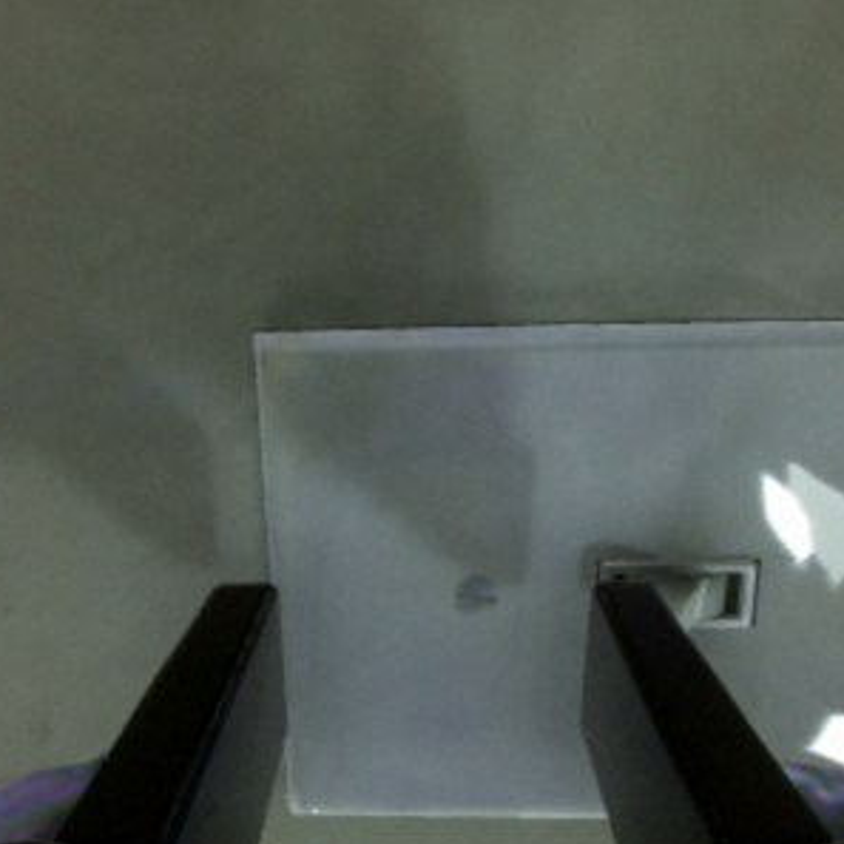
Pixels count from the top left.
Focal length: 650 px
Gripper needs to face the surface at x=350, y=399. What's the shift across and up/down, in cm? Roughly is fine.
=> 1 to the left, 3 up
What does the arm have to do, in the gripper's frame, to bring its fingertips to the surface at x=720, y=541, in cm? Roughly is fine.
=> 4 to the right, 1 up, 2 forward
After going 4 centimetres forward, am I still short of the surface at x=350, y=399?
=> No
